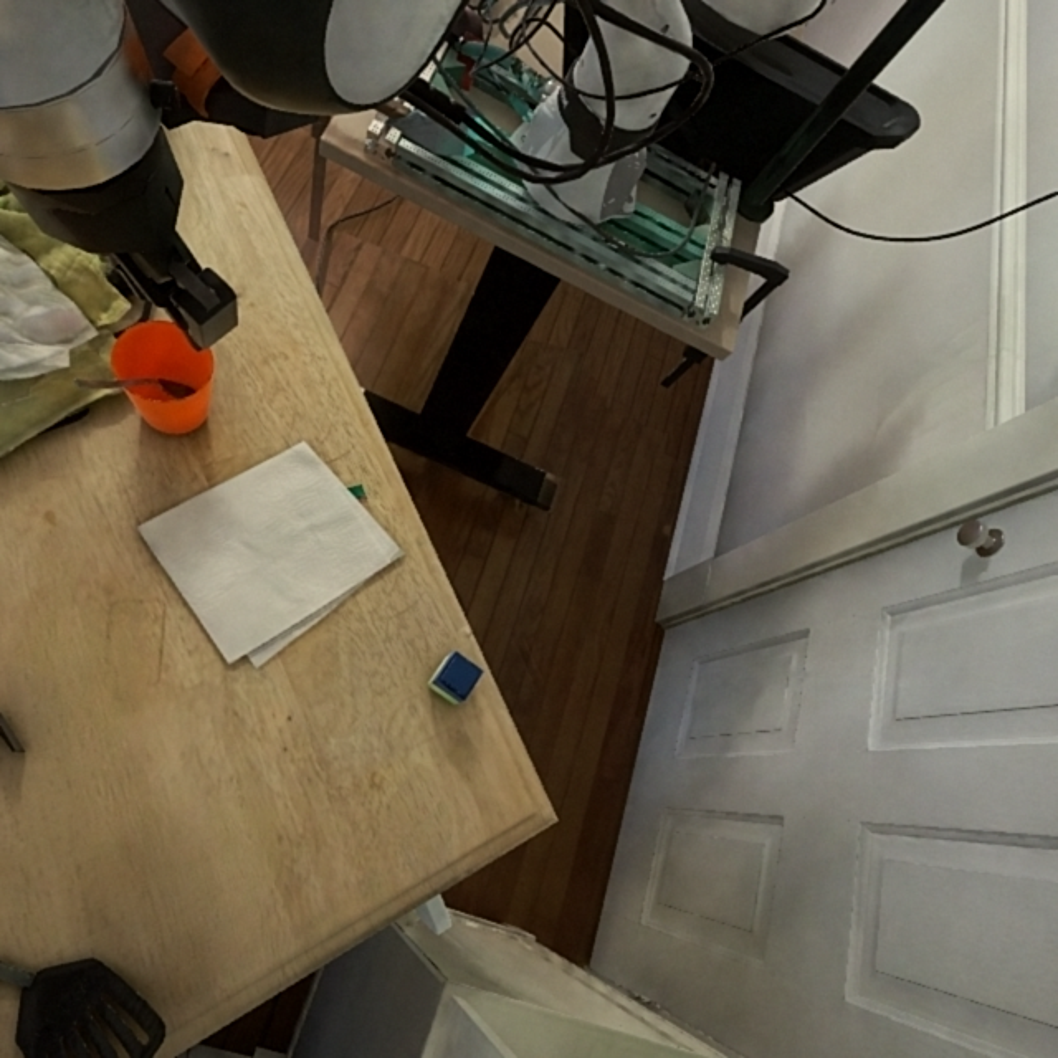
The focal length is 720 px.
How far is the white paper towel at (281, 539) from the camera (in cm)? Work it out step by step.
Physical size ≈ 18.7 cm
Opposite edges: (188, 603), (361, 485)
Size in pixels = √((361 − 188)² + (603 − 485)²) = 209 px
Distance = focal length × physical size ÷ size in pixels = 720 × 18.7 ÷ 209 = 64.4 cm
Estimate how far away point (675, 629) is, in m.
1.768
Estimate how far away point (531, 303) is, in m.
1.191
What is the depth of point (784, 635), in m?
1.348
